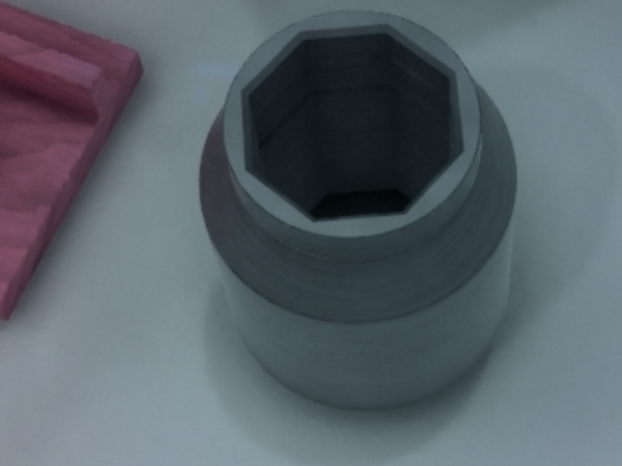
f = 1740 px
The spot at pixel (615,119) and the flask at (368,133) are 5.8cm apart.
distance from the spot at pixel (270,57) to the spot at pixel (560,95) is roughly 8.5cm
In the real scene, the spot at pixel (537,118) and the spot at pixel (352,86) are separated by 6.0cm, point to point.
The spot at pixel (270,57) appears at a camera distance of 27.3cm.
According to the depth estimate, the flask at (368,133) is 30.4cm from the camera.
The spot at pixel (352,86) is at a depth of 28.9cm.
